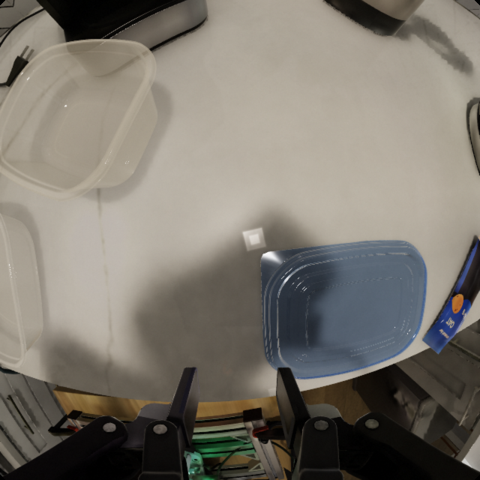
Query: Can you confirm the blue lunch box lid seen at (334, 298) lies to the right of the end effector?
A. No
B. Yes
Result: B.
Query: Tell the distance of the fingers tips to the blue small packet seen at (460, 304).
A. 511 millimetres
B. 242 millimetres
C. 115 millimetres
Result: B.
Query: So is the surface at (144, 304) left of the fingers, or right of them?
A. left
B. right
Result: A.
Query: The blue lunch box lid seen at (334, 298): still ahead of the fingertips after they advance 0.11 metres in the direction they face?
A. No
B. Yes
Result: A.
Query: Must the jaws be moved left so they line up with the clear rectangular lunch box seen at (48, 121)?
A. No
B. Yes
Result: B.
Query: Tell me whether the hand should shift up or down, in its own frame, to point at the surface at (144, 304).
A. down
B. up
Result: B.
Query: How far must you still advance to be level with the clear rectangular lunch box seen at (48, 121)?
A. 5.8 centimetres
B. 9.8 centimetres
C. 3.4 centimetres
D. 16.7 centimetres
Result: A.
